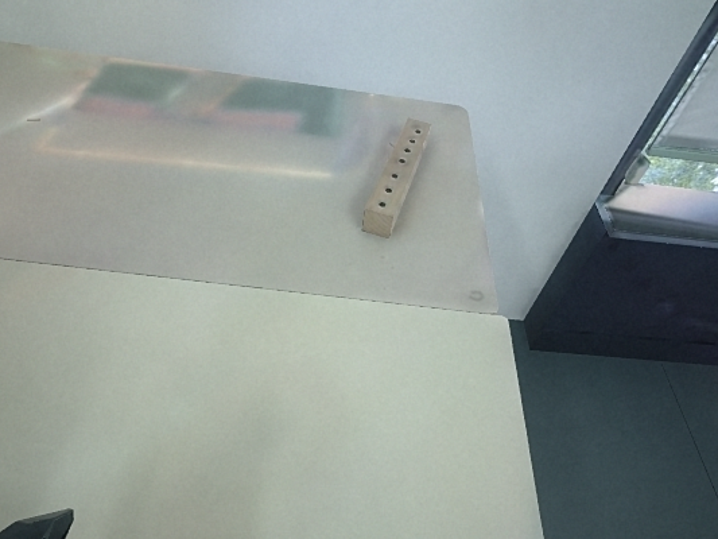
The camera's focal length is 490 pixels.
(1) What's the z-distance of the surface at column 112, row 390 from the camera? Answer in a sentence.
Solution: The estimated depth of the surface at column 112, row 390 from the camera is 15.5 inches.
(2) Ranking the surface at column 310, row 491 and the wooden block at column 388, row 193 by distance from the camera, which comes out farther? Answer in a sentence.
Solution: Between the surface at column 310, row 491 and the wooden block at column 388, row 193, the one lying at greater depth is the wooden block at column 388, row 193.
(3) Estimate the distance between the camera and the surface at column 253, row 204. Answer in a sentence.
Solution: Relative to the camera, the surface at column 253, row 204 sits at a depth of 21.7 inches.
(4) Give me the depth of the surface at column 495, row 255. Answer in a sentence.
Solution: The distance between the lens and the surface at column 495, row 255 is 49.6 inches.
(5) Seen from the camera, which is farther off, the surface at column 117, row 332 or the surface at column 454, row 519? Answer in a sentence.
Solution: Comparing the surface at column 454, row 519 and the surface at column 117, row 332, the more distant object is the surface at column 117, row 332.
